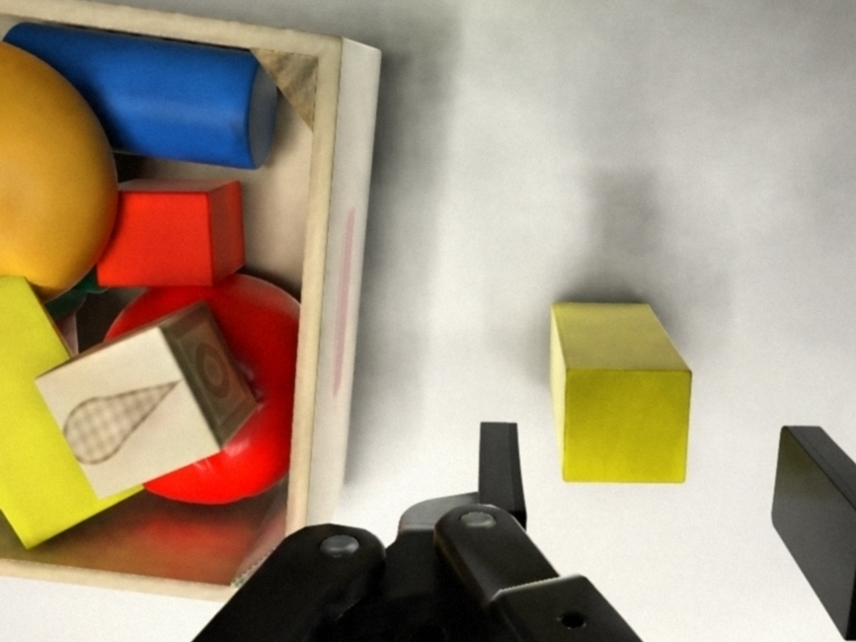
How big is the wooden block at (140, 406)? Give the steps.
True size ~ 3.9 cm
Endpoints: (67, 443), (234, 359)
Apparent size = sqrt((234 - 67)**2 + (443 - 359)**2) = 187 px
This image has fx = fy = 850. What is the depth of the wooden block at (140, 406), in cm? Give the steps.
Depth = focal length * true size / apparent size = 850 * 3.9 / 187 = 17.7 cm
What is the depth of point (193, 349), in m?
0.186
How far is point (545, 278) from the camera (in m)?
0.248
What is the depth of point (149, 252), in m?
0.211
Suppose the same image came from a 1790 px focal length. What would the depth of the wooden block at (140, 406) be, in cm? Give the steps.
Depth = focal length * true size / apparent size = 1790 * 3.9 / 187 = 37.3 cm
